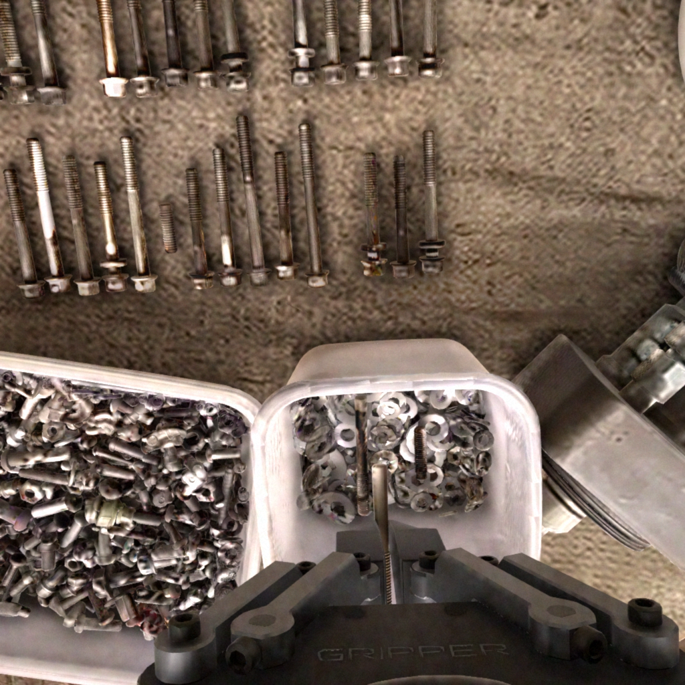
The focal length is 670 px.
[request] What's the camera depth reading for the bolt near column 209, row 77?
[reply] 9.8 inches.
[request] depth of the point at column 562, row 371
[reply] 10.0 inches.
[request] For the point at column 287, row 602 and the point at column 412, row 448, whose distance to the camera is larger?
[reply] The point at column 412, row 448.
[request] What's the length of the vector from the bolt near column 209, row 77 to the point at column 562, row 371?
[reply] 6.8 inches.
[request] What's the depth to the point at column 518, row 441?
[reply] 9.4 inches.
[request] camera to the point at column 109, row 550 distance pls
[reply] 11.3 inches.
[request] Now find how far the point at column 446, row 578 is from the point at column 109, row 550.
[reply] 7.5 inches.
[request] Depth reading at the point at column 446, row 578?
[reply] 5.7 inches.
